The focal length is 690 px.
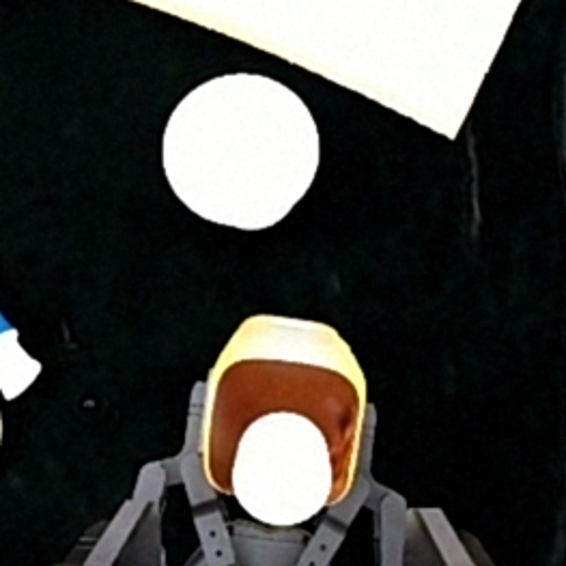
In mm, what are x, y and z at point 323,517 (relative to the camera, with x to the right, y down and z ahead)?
(18, 102, 287)

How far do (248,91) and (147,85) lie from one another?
0.091 metres

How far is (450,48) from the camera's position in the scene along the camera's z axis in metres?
0.387

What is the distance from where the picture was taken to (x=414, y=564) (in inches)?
5.20

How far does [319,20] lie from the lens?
1.266 ft

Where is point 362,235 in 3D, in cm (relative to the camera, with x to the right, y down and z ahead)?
(4.6, -2.8, 39.9)

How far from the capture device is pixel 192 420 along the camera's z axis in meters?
0.302

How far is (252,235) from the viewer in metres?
0.400

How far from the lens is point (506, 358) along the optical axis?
0.400m

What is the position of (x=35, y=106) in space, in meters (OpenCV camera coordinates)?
(-0.150, -0.112, 0.398)

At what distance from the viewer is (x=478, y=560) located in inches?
4.80

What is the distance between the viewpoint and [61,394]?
404 mm

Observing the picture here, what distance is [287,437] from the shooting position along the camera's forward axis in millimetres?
192
